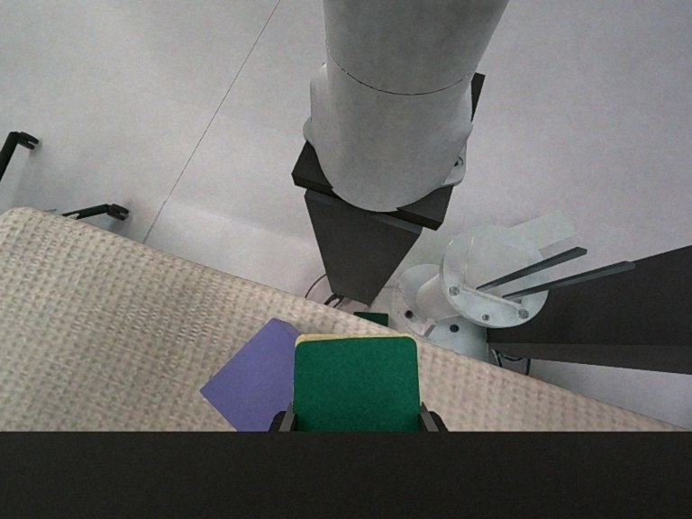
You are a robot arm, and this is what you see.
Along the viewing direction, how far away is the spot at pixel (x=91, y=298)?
31.0 cm
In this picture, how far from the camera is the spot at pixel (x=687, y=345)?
36.9 cm
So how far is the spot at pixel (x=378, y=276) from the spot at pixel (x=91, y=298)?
42.4 cm
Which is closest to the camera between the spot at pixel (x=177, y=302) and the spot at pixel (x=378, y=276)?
the spot at pixel (x=177, y=302)
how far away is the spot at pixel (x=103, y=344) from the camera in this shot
29.8 cm
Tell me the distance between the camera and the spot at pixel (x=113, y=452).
2.6 cm
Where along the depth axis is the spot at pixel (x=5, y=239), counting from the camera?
32.7 cm
